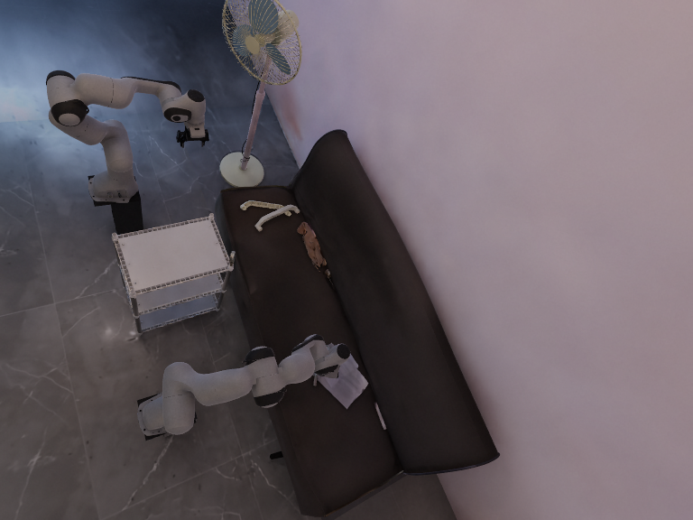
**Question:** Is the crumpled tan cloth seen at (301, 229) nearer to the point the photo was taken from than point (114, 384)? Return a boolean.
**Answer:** False

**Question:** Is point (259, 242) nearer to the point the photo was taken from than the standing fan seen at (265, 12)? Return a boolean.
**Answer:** False

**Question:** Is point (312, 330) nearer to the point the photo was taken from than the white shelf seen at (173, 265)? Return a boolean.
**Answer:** False

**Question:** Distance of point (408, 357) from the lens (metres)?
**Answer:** 2.1 m

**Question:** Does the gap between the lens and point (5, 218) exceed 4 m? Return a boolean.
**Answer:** False

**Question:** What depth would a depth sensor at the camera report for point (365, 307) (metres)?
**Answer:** 2.3 m

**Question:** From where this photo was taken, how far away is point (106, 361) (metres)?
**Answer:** 2.2 m

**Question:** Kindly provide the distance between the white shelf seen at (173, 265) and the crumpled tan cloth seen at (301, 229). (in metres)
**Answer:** 0.9 m

